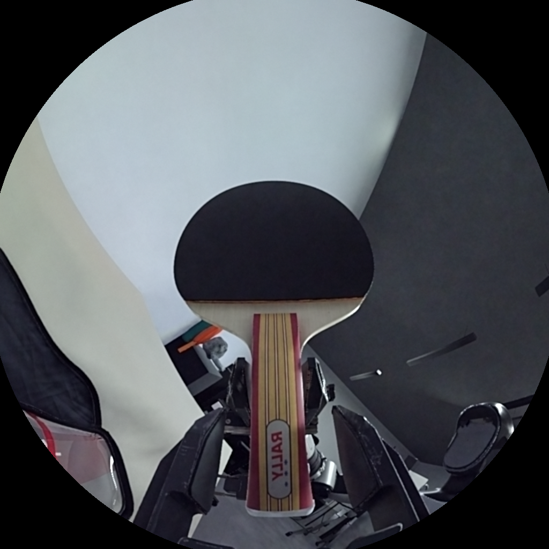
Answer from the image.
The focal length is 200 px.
Query: Given the table tennis paddle seen at 256,272 and the point at 195,316, return the one closer to the camera.
Result: The table tennis paddle seen at 256,272.
Query: Given the point at 235,85 and the point at 191,240, return the one closer to the camera.
Result: The point at 191,240.
Query: Given the point at 207,471 and the point at 165,307, return the one closer to the camera.
Result: The point at 207,471.
Query: Given the point at 387,104 and the point at 109,371, return the one closer to the camera.
Result: The point at 109,371.
Query: Now find how far the point at 235,85 is from the point at 109,371. Roughly is fine.
Result: 84 cm.
